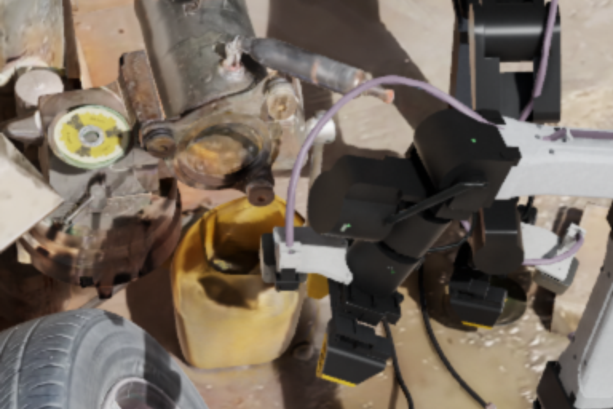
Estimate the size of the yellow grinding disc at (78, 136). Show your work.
Actual size: about 8.5 cm
Opposite edges: (47, 136), (133, 136)
Size in the image = 133 - 47 = 86 px
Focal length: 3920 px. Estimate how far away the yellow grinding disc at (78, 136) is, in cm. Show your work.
Depth = focal length * actual size / size in the image = 3920 * 8.5 / 86 = 387.4 cm
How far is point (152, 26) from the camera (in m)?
3.930
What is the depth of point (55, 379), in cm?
372.6
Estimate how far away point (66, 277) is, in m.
3.985
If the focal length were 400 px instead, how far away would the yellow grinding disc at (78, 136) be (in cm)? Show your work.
Depth = focal length * actual size / size in the image = 400 * 8.5 / 86 = 39.5 cm
